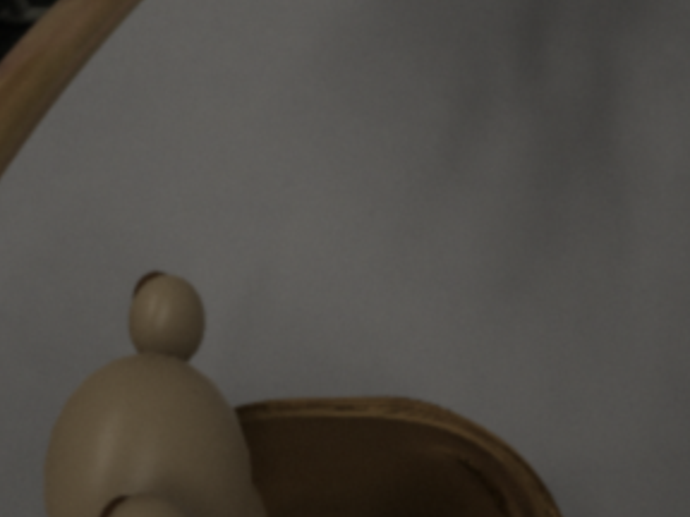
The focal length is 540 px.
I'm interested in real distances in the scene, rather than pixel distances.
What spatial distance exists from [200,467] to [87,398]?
12 millimetres

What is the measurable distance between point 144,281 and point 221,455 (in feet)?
0.071

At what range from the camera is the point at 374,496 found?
112 mm

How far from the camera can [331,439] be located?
0.258 ft

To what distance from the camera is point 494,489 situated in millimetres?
76

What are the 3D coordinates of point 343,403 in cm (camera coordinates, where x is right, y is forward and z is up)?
(0.0, 6.5, -1.8)

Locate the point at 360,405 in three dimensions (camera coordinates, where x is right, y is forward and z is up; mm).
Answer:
(2, 65, -18)

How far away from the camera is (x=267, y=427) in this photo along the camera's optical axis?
2.87 inches

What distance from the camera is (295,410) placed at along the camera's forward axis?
66 mm

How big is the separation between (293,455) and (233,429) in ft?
0.132

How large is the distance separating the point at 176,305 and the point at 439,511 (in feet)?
0.279

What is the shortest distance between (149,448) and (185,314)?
1.6 centimetres

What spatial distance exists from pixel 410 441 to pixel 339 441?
0.036 ft

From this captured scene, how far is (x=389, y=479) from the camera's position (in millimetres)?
104

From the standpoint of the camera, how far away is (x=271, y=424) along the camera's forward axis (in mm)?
72

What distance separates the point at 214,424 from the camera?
0.047 meters

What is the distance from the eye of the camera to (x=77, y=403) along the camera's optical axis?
45 millimetres

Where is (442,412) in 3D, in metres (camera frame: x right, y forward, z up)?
(0.012, 0.065, -0.019)
